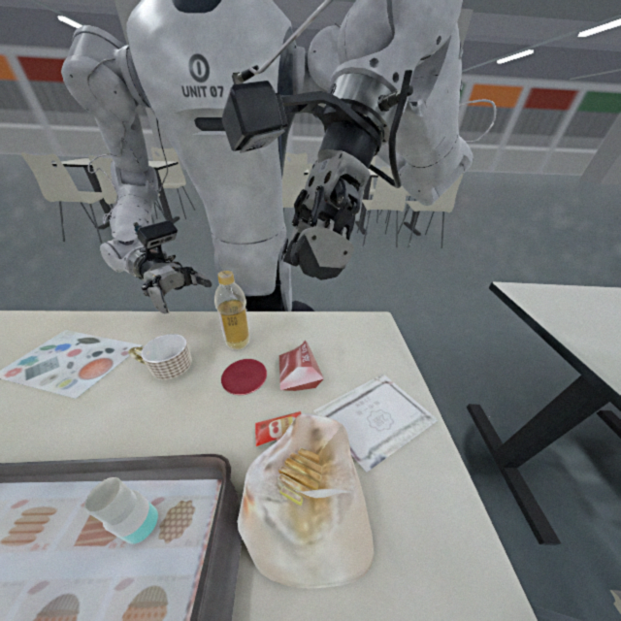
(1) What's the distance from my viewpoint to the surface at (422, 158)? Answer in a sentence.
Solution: The picture puts the surface at (422, 158) at a depth of 37 centimeters.
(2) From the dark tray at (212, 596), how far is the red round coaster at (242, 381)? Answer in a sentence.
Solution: The estimated distance from the red round coaster at (242, 381) to the dark tray at (212, 596) is 28 centimeters.
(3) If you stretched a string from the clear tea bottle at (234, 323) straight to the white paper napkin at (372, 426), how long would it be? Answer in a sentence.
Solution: The Euclidean distance from the clear tea bottle at (234, 323) to the white paper napkin at (372, 426) measures 33 centimeters.
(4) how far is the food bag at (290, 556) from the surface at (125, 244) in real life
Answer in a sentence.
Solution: The distance separating the surface at (125, 244) and the food bag at (290, 556) is roughly 68 centimeters.
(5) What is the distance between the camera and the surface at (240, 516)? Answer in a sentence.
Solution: From where the picture was taken, the surface at (240, 516) is about 28 centimeters away.
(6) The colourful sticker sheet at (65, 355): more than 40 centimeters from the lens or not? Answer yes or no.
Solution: yes
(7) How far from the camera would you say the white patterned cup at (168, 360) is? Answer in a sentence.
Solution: In camera coordinates, the white patterned cup at (168, 360) has a depth of 45 centimeters.
